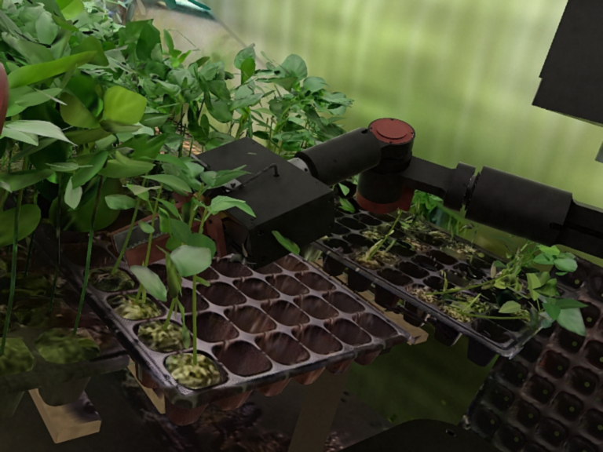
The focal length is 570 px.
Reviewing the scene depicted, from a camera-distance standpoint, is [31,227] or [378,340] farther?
[378,340]

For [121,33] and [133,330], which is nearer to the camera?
[133,330]

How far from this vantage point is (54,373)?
34.4 centimetres

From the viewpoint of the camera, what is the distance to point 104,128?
318 mm

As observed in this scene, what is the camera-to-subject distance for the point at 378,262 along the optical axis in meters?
0.722

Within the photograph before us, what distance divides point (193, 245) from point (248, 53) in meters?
0.559

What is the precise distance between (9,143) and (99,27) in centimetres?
35.8

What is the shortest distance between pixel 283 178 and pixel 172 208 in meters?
0.114

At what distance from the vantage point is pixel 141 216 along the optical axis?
0.631 meters

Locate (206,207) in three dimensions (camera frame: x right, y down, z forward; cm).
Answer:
(-6.3, -1.2, 37.6)

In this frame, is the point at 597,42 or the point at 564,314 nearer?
the point at 597,42

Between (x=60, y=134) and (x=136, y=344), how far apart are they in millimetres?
188

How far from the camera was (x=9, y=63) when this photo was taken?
30.6 centimetres

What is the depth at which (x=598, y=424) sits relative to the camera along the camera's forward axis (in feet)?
2.660

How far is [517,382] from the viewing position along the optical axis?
88.9 centimetres

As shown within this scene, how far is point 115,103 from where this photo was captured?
0.359m

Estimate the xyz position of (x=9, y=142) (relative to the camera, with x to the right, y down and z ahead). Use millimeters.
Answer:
(-179, -51, 347)
